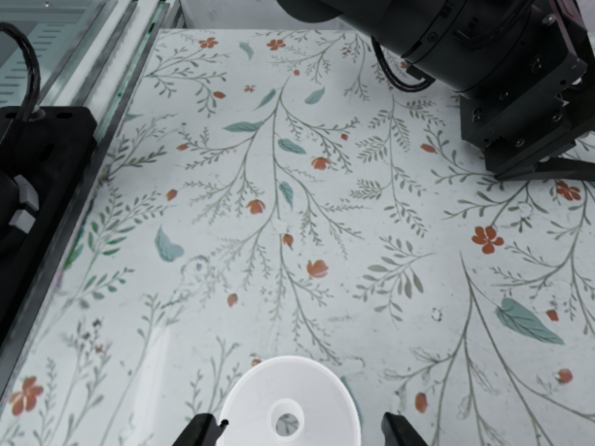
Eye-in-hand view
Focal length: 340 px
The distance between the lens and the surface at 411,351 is 16.7 centimetres.
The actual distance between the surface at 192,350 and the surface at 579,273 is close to 21.6 centimetres.
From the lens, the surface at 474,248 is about 19.9 centimetres away.
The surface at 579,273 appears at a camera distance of 19.1 centimetres.
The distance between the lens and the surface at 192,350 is 16.6 centimetres.
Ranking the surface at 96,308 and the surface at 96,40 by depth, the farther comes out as the surface at 96,40.
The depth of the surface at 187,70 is 29.1 centimetres.
